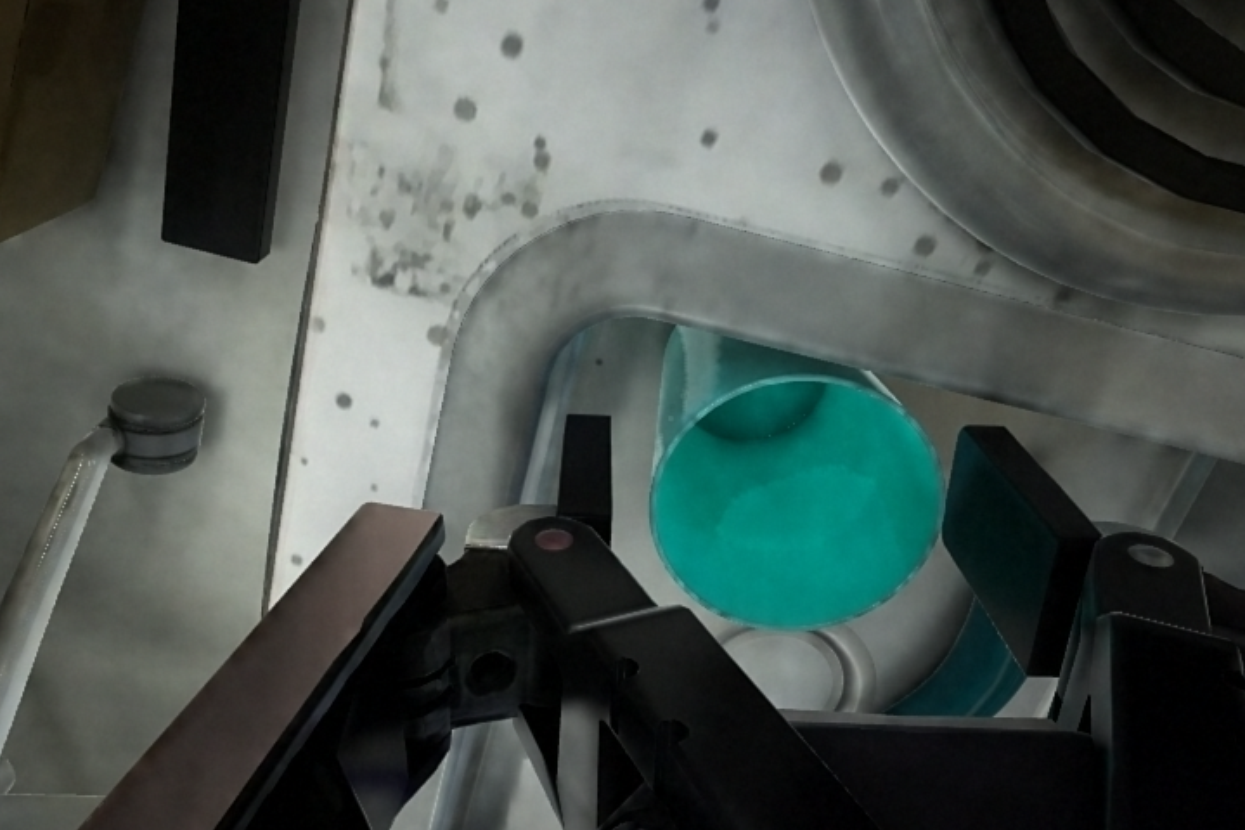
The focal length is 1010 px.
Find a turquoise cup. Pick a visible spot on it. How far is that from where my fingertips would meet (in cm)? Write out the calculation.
Where the fingertips would meet: at (776, 450), depth ≈ 16.8 cm
Turquoise cup: at (735, 518), depth ≈ 20.3 cm
Ahead = object depth − fingertip depth = 20.3 − 16.8 = 3.5 cm
Right of the fingertips ≈ -0.1 cm
Down from the fingertips ≈ 1.5 cm
Distance = √(ahead² + right² + down²) = √(3.5² + (-0.1)² + 1.5²) = 3.8 cm
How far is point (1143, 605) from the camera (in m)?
0.109
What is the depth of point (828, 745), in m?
0.091
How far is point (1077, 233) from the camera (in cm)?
13.3
